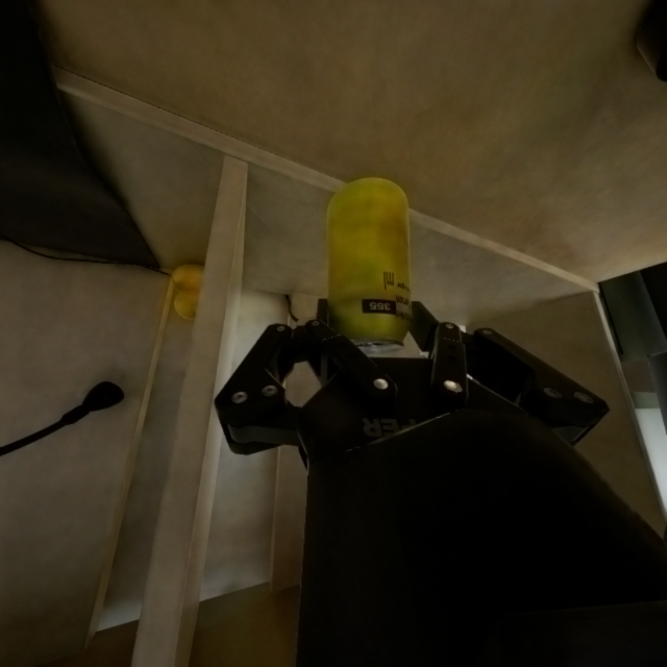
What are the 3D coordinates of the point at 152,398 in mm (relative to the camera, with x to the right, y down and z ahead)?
(-283, 102, 342)

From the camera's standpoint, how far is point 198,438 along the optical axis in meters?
0.128

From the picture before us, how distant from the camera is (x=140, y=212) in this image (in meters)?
0.234

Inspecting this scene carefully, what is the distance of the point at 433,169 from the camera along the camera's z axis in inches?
7.94

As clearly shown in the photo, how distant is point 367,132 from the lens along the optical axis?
0.174m

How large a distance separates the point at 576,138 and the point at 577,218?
0.399 ft

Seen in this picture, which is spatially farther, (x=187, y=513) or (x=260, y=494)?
(x=260, y=494)

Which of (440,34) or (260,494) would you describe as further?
(260,494)

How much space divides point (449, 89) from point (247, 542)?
573 mm

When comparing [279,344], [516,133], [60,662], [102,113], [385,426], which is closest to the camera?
[385,426]

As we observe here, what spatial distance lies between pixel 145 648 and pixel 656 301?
66.79 inches

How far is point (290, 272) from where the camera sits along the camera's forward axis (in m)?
0.350

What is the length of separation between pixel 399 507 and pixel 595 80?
0.274m

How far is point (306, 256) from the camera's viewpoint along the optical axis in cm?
30.8

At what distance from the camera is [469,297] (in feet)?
1.410

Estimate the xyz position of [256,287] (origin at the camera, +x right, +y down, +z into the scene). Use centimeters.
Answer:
(-14.1, -8.5, 40.3)

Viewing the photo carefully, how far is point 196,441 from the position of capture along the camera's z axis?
0.417 feet
